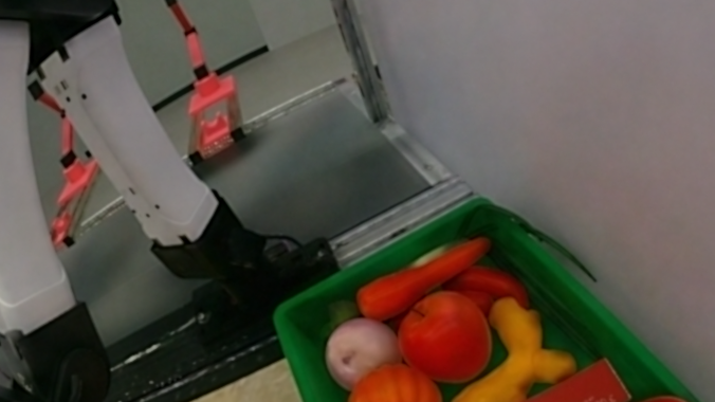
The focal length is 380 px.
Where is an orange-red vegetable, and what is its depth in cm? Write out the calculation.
Location: (435, 271)
Opposite edges: (331, 325), (490, 245)
Apparent span = sqrt((490 - 331)^2 + (325 - 245)^2) = 178 px
Physical span: about 17.2 cm
Distance from the camera = focal length * physical span / apparent span = 380 * 17.2 / 178 = 36.7 cm
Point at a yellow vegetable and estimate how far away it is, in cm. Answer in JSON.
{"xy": [510, 376], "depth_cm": 28.1}
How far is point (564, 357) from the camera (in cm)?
28.6
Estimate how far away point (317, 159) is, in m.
0.624
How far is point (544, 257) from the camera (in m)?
0.319
